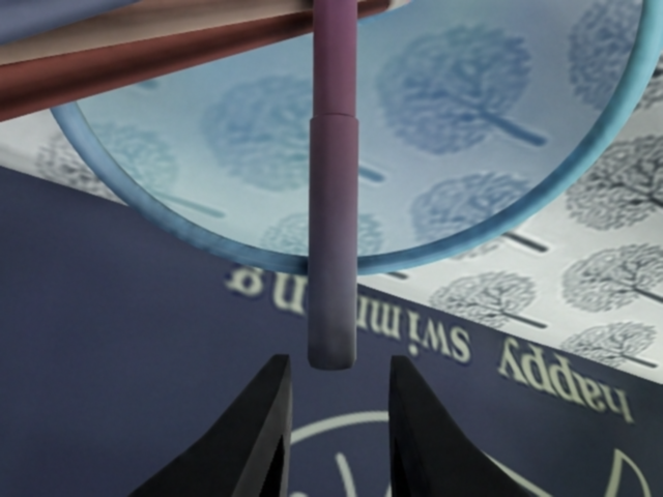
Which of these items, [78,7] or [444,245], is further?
[444,245]

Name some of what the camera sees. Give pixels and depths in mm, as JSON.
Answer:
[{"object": "pink-purple stick", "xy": [339, 346], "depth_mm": 110}]

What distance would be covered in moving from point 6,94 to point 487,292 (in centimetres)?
24.8

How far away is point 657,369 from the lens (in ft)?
1.15

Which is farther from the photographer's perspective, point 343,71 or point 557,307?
point 557,307

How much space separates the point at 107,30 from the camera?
80 mm

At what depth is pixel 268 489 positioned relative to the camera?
0.10 meters

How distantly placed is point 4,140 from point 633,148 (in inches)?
9.03

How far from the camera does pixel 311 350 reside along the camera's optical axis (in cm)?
11.1

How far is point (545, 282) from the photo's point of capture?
0.934ft

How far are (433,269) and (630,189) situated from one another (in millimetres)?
87

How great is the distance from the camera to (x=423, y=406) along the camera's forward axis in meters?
0.09

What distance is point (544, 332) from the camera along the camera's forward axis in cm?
31.7

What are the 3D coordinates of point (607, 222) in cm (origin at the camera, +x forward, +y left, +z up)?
(25.6, -11.8, 1.1)

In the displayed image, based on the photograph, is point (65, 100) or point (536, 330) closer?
point (65, 100)

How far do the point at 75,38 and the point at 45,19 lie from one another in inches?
0.61

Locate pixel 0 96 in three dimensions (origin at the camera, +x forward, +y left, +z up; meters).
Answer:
(0.072, 0.040, 0.018)

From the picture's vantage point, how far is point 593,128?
98mm
